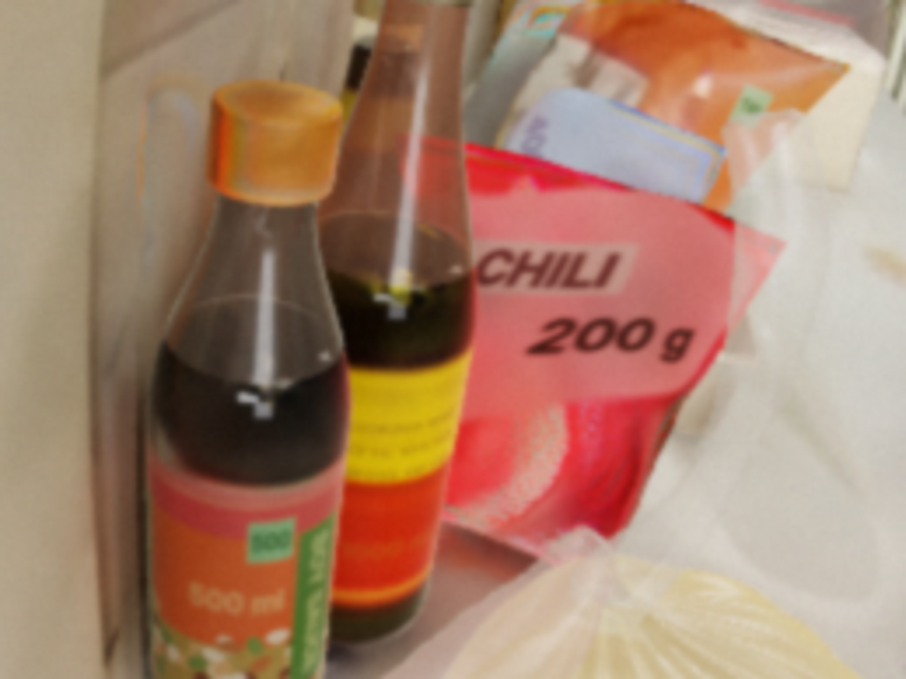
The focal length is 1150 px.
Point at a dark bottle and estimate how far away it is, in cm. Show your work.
Pixel: (218, 624)
Opposite edges: (146, 477), (341, 477)
Size in the image = 341 - 146 = 195 px
Actual size: about 6.0 cm
Depth = focal length * actual size / size in the image = 1150 * 6.0 / 195 = 35.4 cm
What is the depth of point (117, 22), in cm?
25.4
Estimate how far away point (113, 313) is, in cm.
30.4
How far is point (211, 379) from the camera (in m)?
0.309
